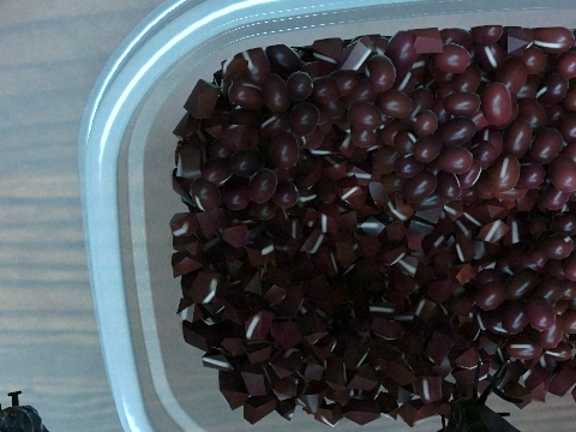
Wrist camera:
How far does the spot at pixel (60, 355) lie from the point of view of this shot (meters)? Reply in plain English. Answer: Seen from the camera, the spot at pixel (60, 355) lies at a depth of 0.223 meters.
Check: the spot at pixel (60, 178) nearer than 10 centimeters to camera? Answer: no
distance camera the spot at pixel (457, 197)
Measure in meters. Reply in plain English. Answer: The camera sees the spot at pixel (457, 197) at a depth of 0.168 meters.
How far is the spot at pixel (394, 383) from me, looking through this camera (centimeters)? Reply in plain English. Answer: The spot at pixel (394, 383) appears at a camera distance of 17.8 centimeters.
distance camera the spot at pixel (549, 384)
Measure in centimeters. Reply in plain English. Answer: The spot at pixel (549, 384) is at a depth of 18.1 centimeters.
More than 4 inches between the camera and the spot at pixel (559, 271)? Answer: yes
